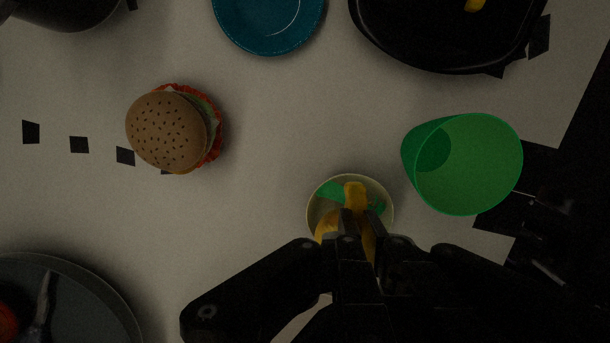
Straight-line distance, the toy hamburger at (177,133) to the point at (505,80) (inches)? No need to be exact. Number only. 12
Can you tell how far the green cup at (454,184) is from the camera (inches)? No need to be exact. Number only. 10
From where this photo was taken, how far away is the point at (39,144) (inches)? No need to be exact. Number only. 11
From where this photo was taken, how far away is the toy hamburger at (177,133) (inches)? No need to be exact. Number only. 9
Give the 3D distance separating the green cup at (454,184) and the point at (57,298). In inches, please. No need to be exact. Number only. 18
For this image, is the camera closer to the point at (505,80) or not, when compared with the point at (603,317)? No.
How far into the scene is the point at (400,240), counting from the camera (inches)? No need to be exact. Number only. 5
